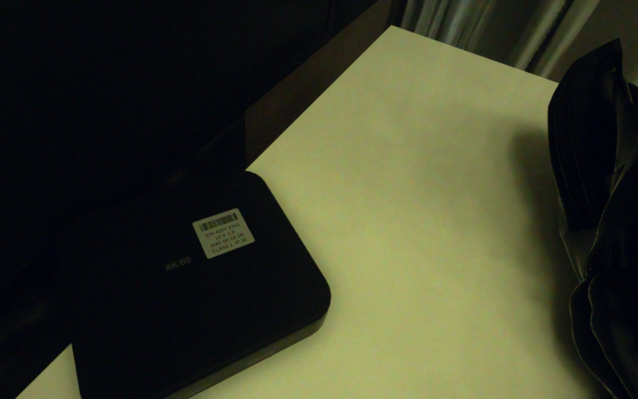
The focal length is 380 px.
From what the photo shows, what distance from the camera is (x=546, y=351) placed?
207mm

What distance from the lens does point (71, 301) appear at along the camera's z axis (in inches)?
6.76

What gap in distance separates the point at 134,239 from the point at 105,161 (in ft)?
0.17

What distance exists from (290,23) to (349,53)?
11.09 inches

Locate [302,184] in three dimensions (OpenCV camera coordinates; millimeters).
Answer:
(-11, -10, 265)

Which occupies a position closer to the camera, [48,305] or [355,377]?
[355,377]

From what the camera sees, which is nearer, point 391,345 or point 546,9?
point 391,345

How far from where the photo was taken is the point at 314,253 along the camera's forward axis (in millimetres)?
229

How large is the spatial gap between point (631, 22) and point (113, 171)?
0.70 m

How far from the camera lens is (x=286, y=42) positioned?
0.34 m

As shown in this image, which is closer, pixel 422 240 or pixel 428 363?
pixel 428 363

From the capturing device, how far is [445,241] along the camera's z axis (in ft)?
0.81

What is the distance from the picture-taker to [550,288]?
0.768 feet

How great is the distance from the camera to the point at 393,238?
24.4 centimetres

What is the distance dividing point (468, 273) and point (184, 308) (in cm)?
16.5

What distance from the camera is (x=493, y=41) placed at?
0.66 m

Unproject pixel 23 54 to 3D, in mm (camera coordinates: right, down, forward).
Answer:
(-118, -58, 152)
